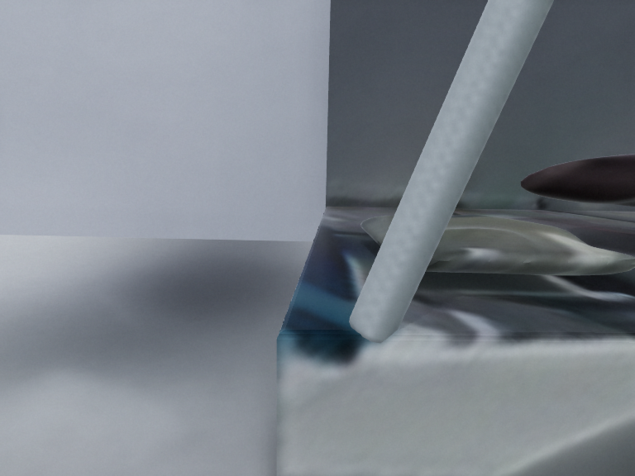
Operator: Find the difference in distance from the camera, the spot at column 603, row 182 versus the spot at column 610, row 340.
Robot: 7.3 cm
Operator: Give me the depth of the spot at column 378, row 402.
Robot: 12.7 cm
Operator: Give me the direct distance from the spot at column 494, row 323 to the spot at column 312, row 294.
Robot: 5.9 cm
